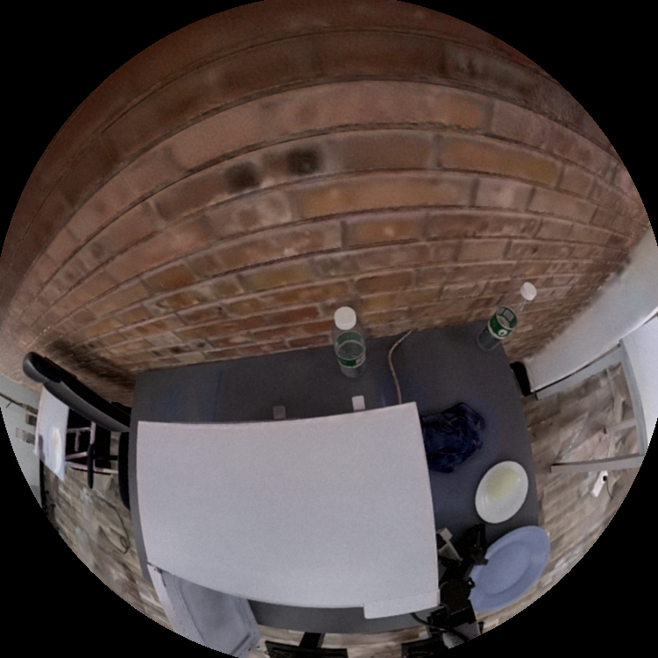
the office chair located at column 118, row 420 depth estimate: 57.9 cm
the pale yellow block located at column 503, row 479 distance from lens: 31.9 cm
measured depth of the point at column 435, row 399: 49.7 cm
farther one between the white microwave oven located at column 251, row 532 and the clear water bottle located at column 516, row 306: the clear water bottle
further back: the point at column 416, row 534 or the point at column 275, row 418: the point at column 275, row 418
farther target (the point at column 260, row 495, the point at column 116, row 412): the point at column 116, row 412
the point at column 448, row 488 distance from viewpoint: 38.9 cm
